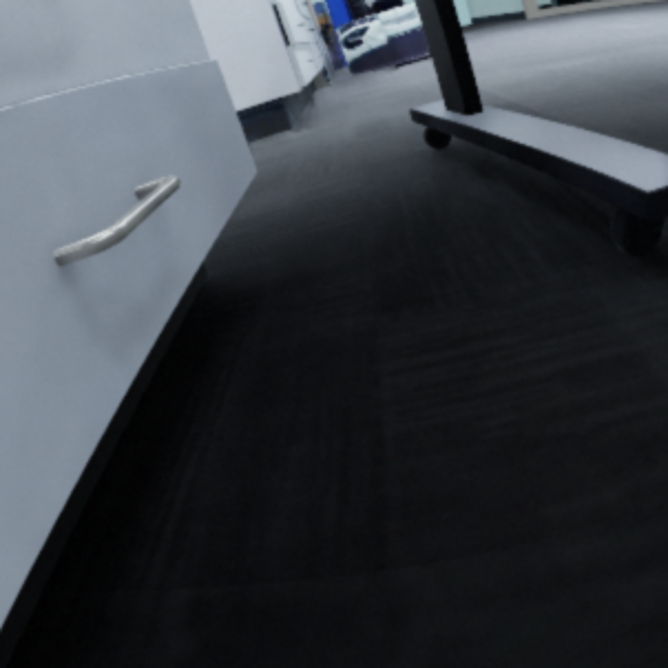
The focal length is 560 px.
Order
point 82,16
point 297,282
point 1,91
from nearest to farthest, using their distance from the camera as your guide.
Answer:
point 1,91 < point 82,16 < point 297,282

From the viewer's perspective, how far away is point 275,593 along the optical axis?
10.33 inches

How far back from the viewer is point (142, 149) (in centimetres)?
32.0

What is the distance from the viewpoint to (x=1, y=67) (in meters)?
0.198

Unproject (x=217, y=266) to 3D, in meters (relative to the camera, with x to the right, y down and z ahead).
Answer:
(-0.153, -0.090, 0.728)

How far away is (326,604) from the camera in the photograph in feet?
0.819

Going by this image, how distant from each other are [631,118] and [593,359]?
28.22 inches

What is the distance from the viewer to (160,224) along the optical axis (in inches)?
12.77

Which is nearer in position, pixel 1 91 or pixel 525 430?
pixel 1 91

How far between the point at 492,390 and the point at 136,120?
28.5 cm

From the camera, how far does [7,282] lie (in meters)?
0.177

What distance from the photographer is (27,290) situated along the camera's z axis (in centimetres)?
18.8

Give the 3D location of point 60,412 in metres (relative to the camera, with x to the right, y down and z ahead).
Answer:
(-0.103, 0.030, 0.193)

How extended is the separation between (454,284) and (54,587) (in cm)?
40.2

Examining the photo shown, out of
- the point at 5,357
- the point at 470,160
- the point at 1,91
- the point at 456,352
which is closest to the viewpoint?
the point at 5,357

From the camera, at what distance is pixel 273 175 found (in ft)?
3.770

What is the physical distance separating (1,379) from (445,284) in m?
0.406

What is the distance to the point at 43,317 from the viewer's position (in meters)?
0.195

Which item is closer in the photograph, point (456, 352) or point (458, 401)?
point (458, 401)

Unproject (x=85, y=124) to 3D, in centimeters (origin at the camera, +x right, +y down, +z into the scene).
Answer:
(-12.5, -10.8, 25.3)

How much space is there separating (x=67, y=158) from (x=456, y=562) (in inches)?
10.50

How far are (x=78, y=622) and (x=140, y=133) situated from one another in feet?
0.975

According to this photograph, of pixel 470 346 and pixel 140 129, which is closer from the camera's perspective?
pixel 140 129
